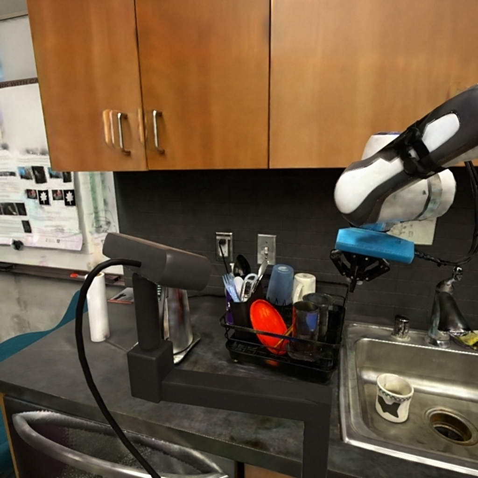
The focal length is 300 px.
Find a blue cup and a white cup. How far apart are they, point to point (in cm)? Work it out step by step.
Blue cup: pixel (280, 276), depth ≈ 100.6 cm
White cup: pixel (397, 400), depth ≈ 75.1 cm
Difference in the image plane ≈ 37.6 cm
Depth difference = 100.6 − 75.1 = 25.5 cm
Distance = √(difference in the image plane² + depth difference²) = √(37.6² + 25.5²) = 45.4 cm
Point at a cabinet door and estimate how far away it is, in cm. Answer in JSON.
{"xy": [96, 45], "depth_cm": 81.1}
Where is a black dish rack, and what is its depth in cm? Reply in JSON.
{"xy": [251, 331], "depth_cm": 73.7}
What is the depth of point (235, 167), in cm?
77.6
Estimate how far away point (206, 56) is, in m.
0.74
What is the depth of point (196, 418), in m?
0.63
